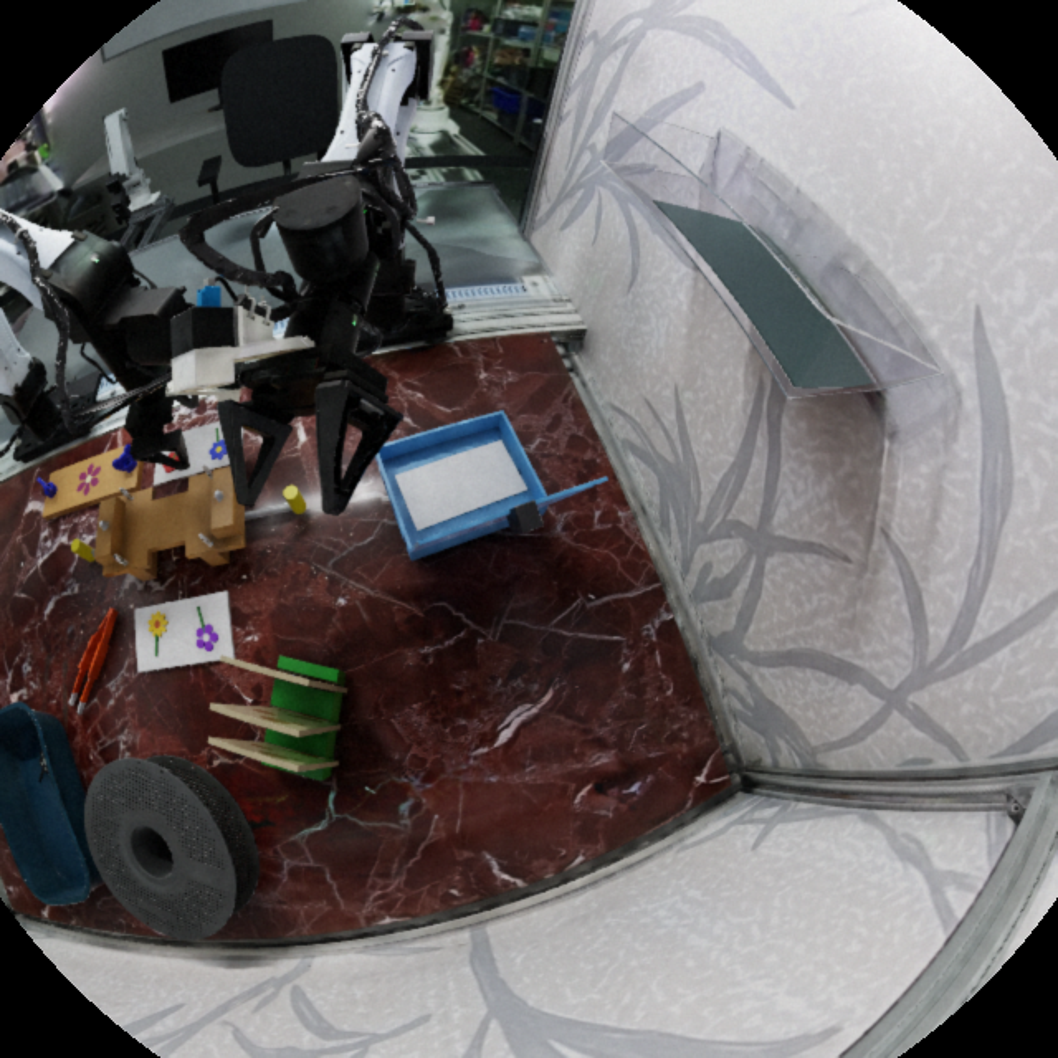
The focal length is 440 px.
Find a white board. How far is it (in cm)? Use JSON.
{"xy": [491, 480], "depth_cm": 52.4}
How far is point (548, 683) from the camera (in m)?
0.46
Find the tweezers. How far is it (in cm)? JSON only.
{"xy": [100, 648], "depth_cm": 33.6}
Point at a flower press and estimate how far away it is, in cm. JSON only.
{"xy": [209, 496], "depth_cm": 41.1}
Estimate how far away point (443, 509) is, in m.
0.50
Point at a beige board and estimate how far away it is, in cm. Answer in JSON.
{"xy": [233, 711], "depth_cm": 25.5}
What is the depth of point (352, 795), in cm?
36.9
